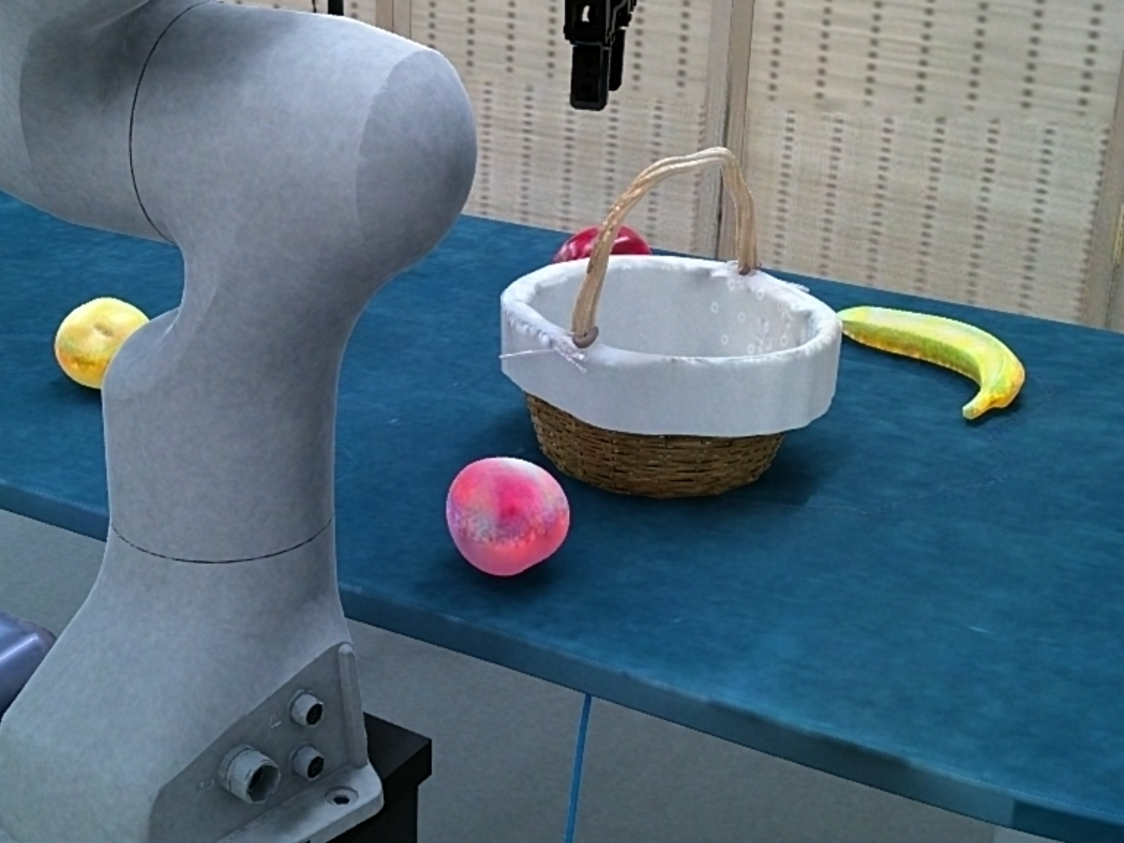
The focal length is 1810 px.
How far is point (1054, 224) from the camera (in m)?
1.96
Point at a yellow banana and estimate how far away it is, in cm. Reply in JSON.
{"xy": [949, 349], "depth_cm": 144.1}
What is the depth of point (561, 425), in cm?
125.4
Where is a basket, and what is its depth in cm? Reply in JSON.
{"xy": [615, 357], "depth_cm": 118.7}
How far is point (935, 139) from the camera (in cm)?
201.6
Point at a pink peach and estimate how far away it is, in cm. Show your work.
Location: (531, 512)
Edges: (453, 538), (559, 486)
Size in the image = √((559 − 453)² + (538 − 486)²) = 118 px
True size ≈ 7.4 cm
Distance = focal length × true size ÷ size in the image = 1810 × 7.4 ÷ 118 = 113.5 cm
